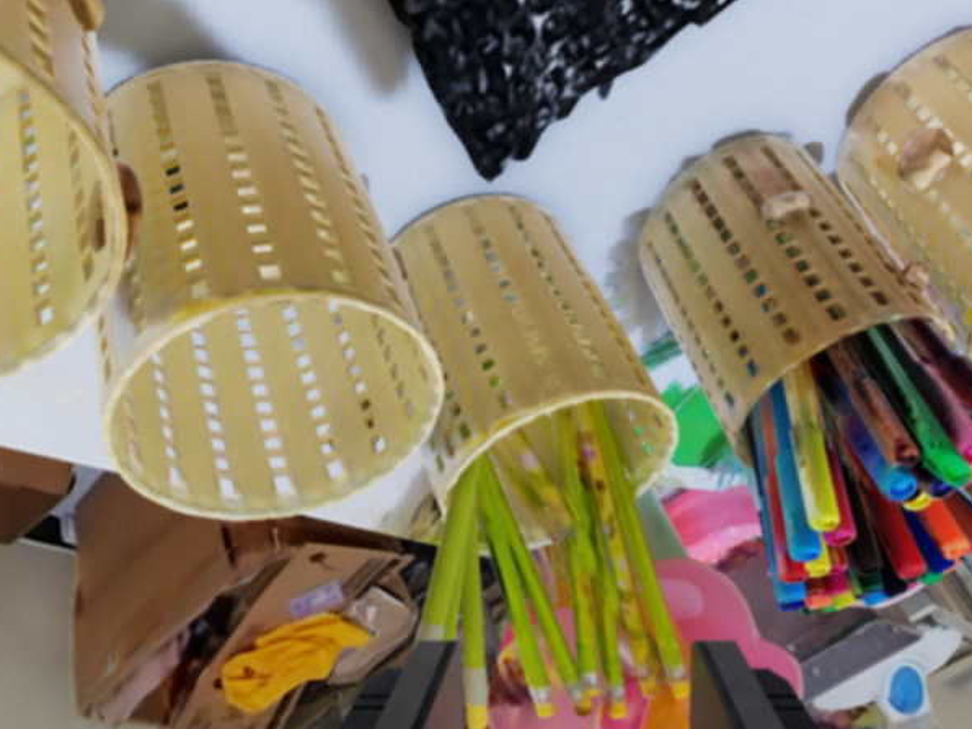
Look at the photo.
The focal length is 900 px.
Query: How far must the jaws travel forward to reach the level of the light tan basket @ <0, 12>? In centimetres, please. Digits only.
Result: 1.4
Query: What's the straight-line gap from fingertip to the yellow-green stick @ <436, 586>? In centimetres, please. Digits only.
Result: 12.0
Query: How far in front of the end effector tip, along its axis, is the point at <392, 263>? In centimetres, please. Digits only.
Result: 10.0
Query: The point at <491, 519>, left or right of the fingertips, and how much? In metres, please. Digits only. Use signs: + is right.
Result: -0.028
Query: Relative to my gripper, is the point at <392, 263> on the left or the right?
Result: left
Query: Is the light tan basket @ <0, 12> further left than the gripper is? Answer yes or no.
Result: yes
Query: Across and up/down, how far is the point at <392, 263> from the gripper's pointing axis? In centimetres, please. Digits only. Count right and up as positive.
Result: -4.8, 7.7
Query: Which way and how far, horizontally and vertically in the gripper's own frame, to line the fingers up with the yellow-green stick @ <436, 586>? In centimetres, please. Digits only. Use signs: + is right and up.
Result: -4.0, -1.4
